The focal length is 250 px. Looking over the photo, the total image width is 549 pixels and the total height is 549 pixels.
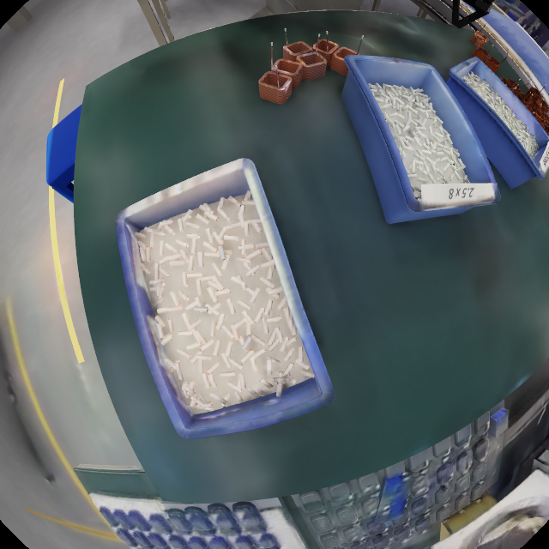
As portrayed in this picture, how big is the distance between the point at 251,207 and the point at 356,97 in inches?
5.88

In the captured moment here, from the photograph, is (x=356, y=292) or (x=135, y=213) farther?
(x=356, y=292)

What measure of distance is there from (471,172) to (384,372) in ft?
0.68

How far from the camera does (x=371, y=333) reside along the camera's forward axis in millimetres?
203

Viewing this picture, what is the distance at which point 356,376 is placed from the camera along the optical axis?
20.1cm

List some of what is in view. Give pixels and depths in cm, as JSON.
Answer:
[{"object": "blue tray", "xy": [363, 105], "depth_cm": 18.2}]

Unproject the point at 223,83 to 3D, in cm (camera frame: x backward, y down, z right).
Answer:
(-22.8, -21.7, -5.8)

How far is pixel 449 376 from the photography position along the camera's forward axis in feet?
0.65

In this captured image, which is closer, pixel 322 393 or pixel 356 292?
pixel 322 393

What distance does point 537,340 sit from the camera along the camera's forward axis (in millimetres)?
193

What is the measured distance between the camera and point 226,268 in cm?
16.8

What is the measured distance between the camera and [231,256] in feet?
0.56

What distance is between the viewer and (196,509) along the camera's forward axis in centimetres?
21.6

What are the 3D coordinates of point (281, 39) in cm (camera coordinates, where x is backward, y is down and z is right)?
(-23.3, -31.1, 1.0)

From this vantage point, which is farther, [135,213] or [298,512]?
[298,512]

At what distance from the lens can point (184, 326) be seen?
16.0 cm

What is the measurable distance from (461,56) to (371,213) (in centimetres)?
39.2

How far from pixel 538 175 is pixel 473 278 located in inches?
5.94
